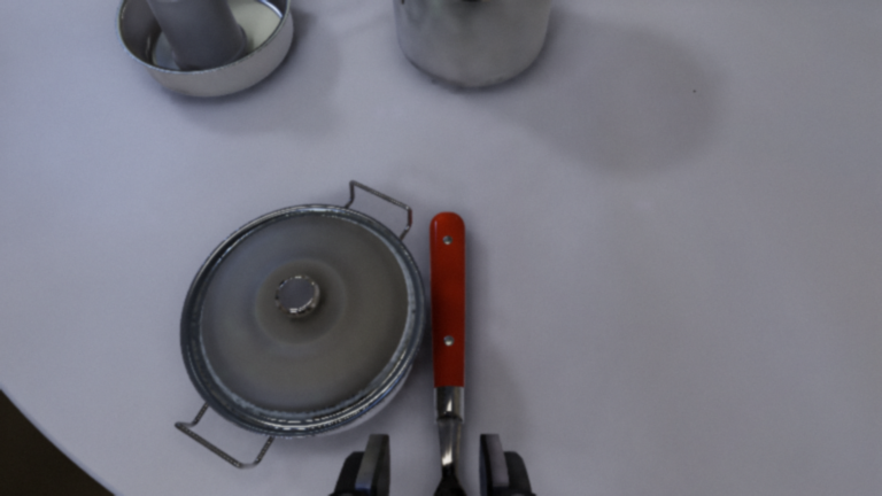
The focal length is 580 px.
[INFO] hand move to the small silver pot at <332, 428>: left: 0.038 meters; up: 0.005 meters; forward: 0.012 meters
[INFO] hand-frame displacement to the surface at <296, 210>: left: 0.062 meters; up: 0.083 meters; forward: 0.064 meters
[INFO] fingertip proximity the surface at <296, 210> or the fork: the fork
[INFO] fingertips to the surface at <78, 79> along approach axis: 0.159 meters
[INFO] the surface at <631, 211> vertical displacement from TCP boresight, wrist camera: up: 0.080 meters
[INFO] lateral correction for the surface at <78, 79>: left: 0.212 meters
